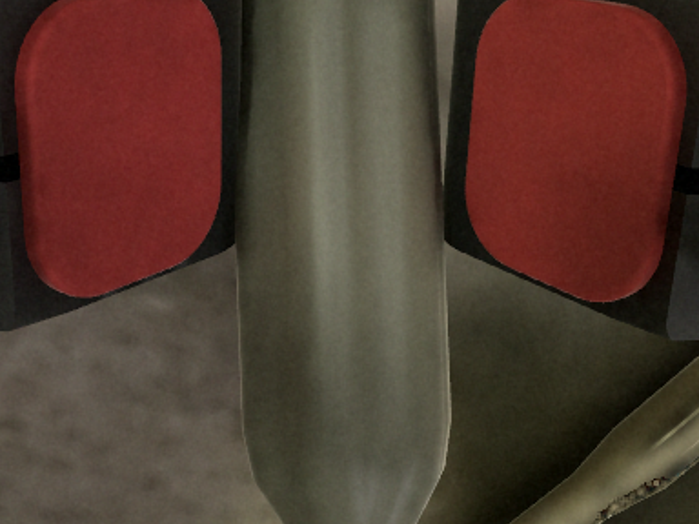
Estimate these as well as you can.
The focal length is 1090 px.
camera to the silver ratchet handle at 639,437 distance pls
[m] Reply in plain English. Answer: The depth is 0.258 m.
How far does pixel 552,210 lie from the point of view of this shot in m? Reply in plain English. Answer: Depth: 0.132 m.
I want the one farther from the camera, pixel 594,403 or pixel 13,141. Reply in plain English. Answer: Pixel 594,403.
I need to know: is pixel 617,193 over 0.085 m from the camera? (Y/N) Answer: Y
